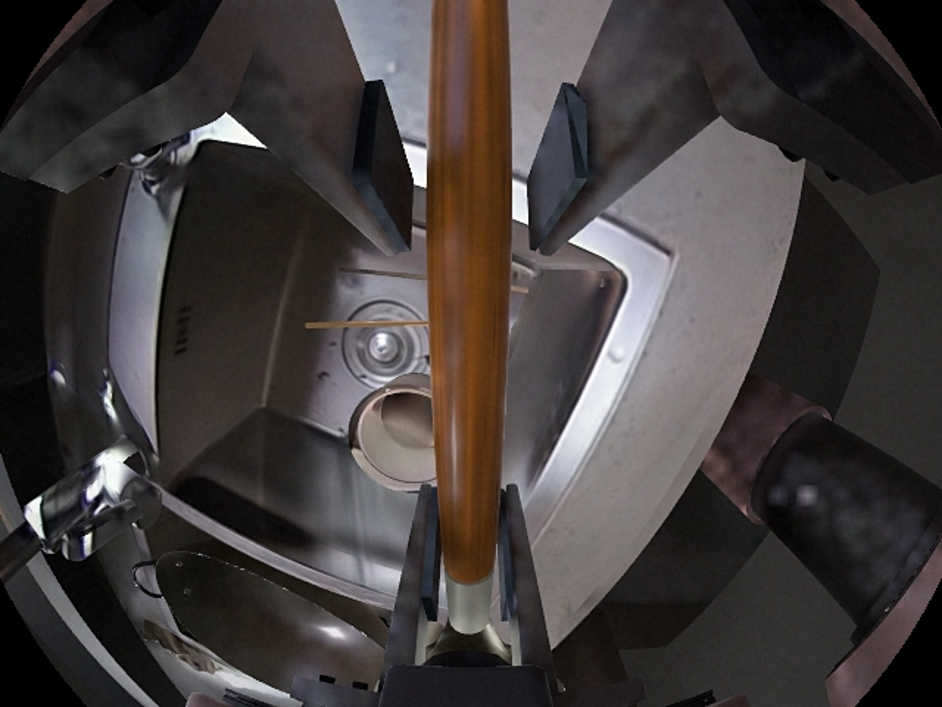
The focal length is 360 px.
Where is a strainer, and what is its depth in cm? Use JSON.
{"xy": [396, 346], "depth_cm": 41.6}
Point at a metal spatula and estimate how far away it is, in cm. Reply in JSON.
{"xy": [479, 342], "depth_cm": 8.5}
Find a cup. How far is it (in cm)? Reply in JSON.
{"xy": [420, 380], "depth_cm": 38.2}
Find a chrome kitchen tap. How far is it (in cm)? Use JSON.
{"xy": [106, 485], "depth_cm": 17.2}
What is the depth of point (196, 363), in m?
0.27
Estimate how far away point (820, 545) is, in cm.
19.4
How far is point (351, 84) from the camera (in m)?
0.04
